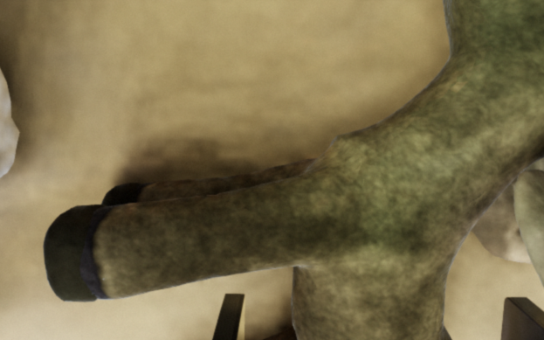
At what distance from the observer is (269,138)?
6.98 inches

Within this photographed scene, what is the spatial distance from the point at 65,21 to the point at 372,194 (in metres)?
0.132

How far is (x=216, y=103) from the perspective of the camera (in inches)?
6.92

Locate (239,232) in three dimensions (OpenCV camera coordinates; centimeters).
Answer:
(-0.9, 1.7, 12.4)

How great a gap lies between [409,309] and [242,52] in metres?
0.108

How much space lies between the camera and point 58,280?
123 mm

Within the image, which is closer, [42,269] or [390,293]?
[390,293]

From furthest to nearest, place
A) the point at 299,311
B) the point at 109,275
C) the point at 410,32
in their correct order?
the point at 410,32 > the point at 299,311 > the point at 109,275

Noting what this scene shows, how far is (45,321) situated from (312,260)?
126mm

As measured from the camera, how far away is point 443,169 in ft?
0.424

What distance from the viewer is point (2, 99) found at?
6.06 inches

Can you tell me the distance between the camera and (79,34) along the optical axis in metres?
0.173

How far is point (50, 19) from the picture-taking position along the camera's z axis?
0.172 meters

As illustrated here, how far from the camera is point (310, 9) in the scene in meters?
0.171

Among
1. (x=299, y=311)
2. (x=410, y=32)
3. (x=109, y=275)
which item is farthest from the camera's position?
(x=410, y=32)

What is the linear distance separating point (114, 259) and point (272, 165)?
0.076 metres

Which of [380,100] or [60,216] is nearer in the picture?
[60,216]

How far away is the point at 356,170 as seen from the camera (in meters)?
0.132

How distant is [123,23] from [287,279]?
0.391 ft

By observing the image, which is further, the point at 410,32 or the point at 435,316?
the point at 410,32

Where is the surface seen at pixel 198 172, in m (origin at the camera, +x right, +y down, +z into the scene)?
(-0.029, 0.001, 0.179)

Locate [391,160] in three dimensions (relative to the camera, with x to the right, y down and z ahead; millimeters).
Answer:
(35, -3, 131)

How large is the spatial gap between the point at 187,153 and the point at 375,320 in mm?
93
